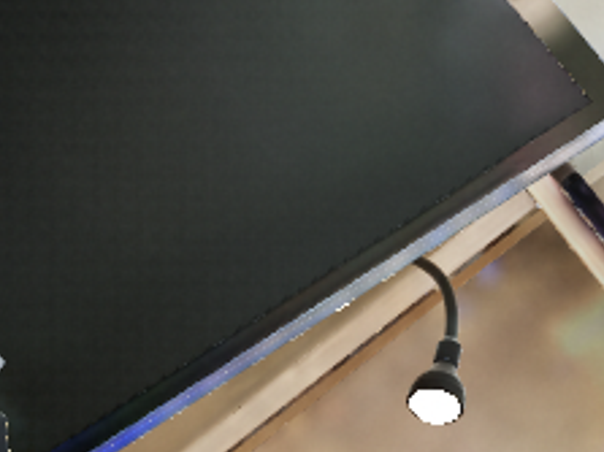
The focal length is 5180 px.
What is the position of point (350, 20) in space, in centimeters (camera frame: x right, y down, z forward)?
(2.4, -10.3, 259.8)

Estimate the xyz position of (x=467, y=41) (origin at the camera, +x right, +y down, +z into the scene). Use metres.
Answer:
(0.081, -0.091, 2.548)

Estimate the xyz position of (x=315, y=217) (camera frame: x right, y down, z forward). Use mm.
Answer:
(7, -4, 2505)

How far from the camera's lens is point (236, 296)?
2490mm

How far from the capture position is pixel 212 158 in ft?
8.43

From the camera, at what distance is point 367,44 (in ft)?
8.46

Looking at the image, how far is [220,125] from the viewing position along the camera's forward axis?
101.77 inches

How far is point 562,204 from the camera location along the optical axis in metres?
3.15

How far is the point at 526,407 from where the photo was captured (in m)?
3.42

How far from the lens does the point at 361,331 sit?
315.4 cm

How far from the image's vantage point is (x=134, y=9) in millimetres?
2669

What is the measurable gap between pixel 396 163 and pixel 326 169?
0.131ft

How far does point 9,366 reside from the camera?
8.287 ft
